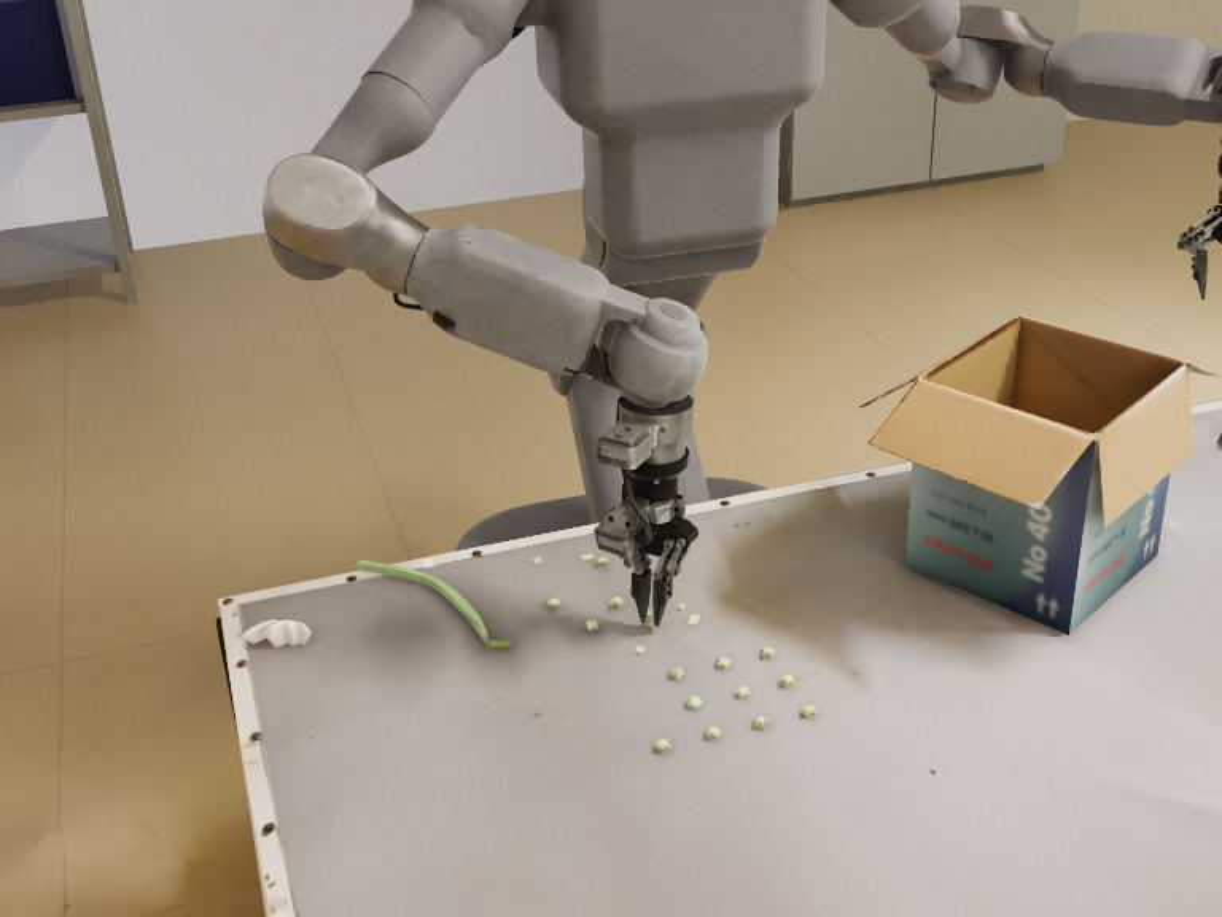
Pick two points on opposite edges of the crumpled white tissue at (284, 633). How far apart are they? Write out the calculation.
Real span ≈ 6.9 cm
Edges: (246, 630), (309, 635)
Span in pixels = √((309 − 246)² + (635 − 630)²) = 63 px
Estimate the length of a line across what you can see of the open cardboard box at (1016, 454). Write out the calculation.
Real span ≈ 31.4 cm
Edges: (968, 592), (1061, 326)
Span in pixels = √((1061 − 968)² + (592 − 326)²) = 282 px
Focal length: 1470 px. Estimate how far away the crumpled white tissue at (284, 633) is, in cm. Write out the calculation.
Depth = focal length × real span ÷ span in pixels = 1470 × 6.9 ÷ 63 = 161.0 cm
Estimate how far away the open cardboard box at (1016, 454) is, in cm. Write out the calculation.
Depth = focal length × real span ÷ span in pixels = 1470 × 31.4 ÷ 282 = 163.7 cm
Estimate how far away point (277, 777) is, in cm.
137.4
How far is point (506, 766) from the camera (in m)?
1.376
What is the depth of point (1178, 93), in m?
1.762
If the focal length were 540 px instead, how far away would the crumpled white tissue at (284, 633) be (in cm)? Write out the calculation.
Depth = focal length × real span ÷ span in pixels = 540 × 6.9 ÷ 63 = 59.1 cm
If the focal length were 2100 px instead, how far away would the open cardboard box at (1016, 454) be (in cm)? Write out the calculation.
Depth = focal length × real span ÷ span in pixels = 2100 × 31.4 ÷ 282 = 233.8 cm
